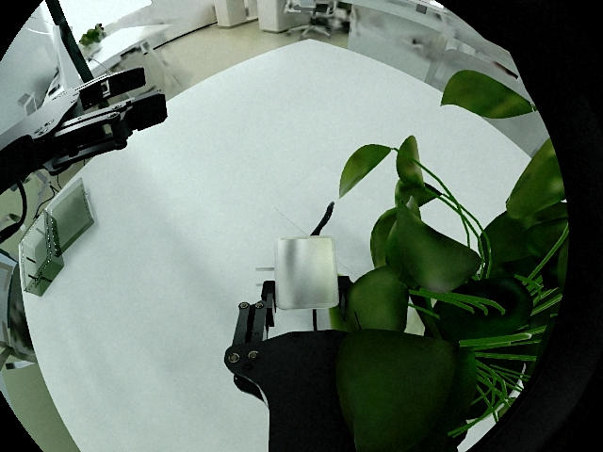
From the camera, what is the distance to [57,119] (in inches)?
2.56

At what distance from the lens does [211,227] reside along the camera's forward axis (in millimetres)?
328

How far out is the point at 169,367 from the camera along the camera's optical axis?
23.3 cm

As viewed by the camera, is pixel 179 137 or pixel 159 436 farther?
pixel 179 137

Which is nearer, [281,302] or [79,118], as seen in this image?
[79,118]

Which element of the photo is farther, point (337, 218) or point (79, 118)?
point (337, 218)

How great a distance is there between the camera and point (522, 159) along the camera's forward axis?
0.421m

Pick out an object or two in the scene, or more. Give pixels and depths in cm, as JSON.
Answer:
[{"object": "small white charger", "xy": [314, 259], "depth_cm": 17.0}, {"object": "open box", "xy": [51, 228], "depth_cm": 29.0}]

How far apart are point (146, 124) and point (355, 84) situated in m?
0.565

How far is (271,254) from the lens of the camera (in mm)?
308

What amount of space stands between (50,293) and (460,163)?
2.841 feet

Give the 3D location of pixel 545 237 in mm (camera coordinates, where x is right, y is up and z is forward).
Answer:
(131, -6, 78)

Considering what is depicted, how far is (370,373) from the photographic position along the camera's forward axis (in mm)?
71

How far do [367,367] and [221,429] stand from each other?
0.854 feet

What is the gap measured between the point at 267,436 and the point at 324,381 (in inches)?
8.43

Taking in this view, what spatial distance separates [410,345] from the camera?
64mm

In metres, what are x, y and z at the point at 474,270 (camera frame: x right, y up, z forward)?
(0.071, -0.018, 0.078)

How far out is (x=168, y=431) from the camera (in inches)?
7.40
